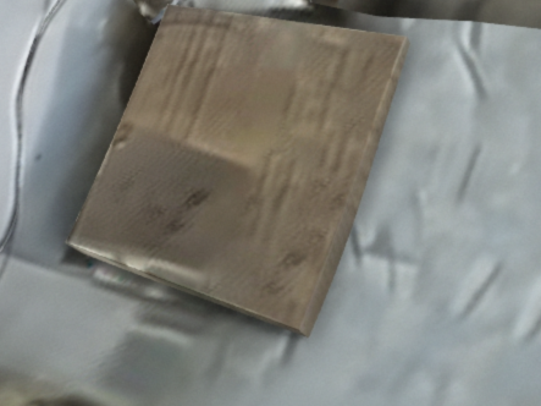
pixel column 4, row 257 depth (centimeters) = 32
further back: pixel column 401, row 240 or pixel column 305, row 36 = pixel column 305, row 36
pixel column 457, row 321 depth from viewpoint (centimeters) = 22
